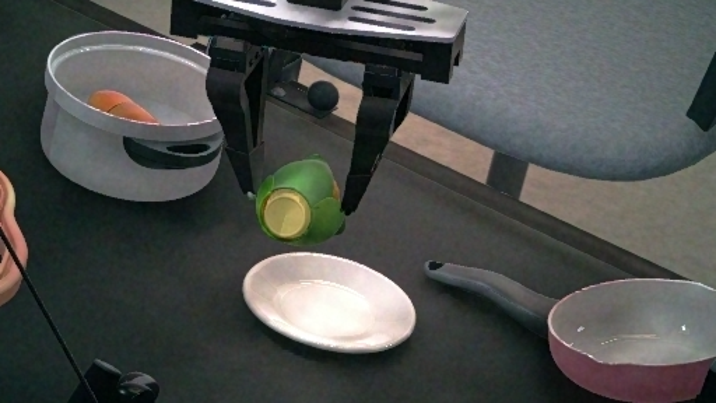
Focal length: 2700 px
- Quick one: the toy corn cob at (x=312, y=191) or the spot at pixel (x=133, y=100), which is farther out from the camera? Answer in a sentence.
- Checking the spot at pixel (x=133, y=100) against the toy corn cob at (x=312, y=191), the farther from the camera turns out to be the spot at pixel (x=133, y=100).
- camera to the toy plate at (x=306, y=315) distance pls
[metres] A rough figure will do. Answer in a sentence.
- The range from the camera to the toy plate at (x=306, y=315) is 1.5 meters.
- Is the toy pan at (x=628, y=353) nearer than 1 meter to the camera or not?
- no
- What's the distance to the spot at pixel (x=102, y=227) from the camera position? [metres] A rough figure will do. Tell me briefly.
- The depth of the spot at pixel (x=102, y=227) is 1.6 meters.
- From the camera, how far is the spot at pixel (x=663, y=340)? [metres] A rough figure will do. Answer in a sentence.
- By my estimate, the spot at pixel (x=663, y=340) is 1.6 meters from the camera.
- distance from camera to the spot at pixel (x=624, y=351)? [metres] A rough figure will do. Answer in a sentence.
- The distance from the camera to the spot at pixel (x=624, y=351) is 1.5 meters.
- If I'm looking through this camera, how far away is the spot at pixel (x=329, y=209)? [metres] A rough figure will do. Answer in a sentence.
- From where the picture was taken, the spot at pixel (x=329, y=209) is about 1.4 meters away.
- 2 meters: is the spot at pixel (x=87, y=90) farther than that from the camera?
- no
